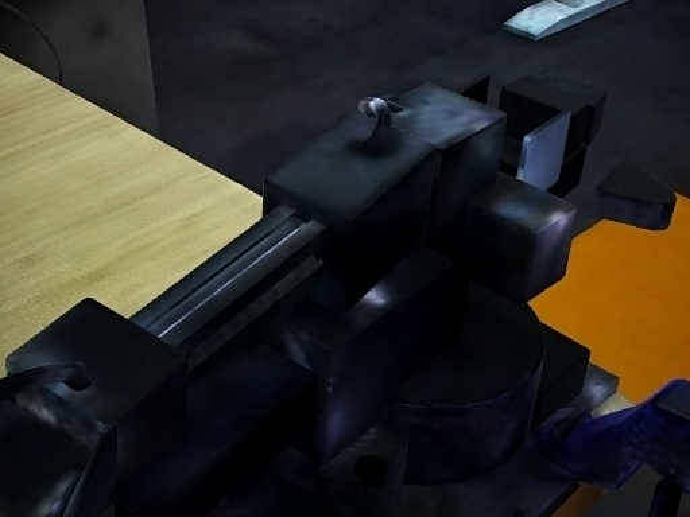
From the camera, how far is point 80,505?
1.164ft

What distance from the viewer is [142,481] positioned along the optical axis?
1.306 ft

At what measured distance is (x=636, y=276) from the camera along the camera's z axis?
2117 mm

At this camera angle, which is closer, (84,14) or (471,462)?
(471,462)

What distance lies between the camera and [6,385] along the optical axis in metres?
0.348

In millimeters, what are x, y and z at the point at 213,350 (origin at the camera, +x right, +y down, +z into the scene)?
(-40, 28, 403)

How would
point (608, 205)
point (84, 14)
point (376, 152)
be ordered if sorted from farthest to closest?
point (84, 14) > point (608, 205) > point (376, 152)

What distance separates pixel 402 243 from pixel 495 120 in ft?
0.192

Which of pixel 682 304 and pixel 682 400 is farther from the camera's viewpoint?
pixel 682 304

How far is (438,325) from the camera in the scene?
501 millimetres

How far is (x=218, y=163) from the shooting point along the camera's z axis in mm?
2330

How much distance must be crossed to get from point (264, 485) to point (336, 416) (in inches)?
1.47

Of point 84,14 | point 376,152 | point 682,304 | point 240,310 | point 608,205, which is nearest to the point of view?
point 240,310

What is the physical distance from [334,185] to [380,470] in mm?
105

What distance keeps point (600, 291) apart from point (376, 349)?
5.430 ft

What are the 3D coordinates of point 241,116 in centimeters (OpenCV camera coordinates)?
(-19.5, -26.9, 248.8)

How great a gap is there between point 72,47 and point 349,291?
103.8 centimetres

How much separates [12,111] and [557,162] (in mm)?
366

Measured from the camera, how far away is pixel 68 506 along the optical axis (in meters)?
0.356

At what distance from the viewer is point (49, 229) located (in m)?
0.657

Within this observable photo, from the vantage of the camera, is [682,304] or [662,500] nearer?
[662,500]

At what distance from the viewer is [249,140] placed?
94.89 inches

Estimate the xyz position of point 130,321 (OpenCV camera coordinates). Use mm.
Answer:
(-63, 18, 387)
